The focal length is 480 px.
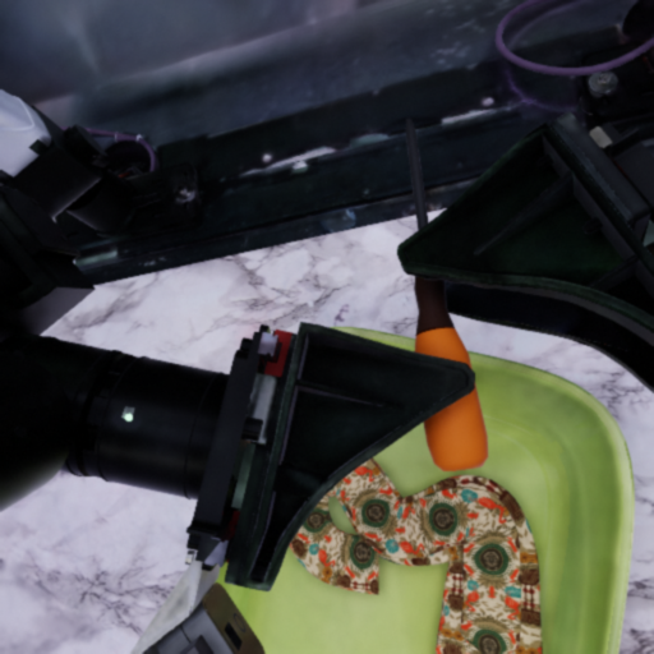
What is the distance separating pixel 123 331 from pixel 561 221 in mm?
471

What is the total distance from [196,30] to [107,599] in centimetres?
65.7

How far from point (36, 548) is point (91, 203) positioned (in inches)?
14.10

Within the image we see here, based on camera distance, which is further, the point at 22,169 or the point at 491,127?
the point at 491,127

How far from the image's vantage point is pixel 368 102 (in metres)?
0.52

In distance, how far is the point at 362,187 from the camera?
0.50m

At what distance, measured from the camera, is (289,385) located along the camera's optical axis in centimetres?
19.0

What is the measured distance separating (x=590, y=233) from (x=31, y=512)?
1.875 ft

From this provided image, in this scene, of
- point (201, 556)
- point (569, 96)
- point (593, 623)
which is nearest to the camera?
point (201, 556)

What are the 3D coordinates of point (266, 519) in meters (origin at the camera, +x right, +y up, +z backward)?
(-0.023, -0.072, -0.178)

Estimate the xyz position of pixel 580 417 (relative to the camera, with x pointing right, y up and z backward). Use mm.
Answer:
(185, -66, -349)

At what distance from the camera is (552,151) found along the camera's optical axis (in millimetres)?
181

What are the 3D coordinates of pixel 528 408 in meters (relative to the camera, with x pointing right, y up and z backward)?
(0.163, -0.066, -0.387)

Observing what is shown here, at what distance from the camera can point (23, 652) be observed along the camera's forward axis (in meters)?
0.47

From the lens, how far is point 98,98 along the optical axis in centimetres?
61.6

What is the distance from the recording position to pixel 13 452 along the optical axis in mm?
148

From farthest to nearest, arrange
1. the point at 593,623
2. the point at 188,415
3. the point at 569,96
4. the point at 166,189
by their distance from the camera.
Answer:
the point at 166,189
the point at 569,96
the point at 593,623
the point at 188,415

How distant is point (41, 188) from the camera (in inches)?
16.37

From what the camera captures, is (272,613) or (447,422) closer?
(447,422)

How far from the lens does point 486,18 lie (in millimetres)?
516

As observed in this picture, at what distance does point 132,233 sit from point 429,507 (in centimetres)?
42.0

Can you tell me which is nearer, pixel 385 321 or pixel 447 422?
pixel 447 422

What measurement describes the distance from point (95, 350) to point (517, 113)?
459mm
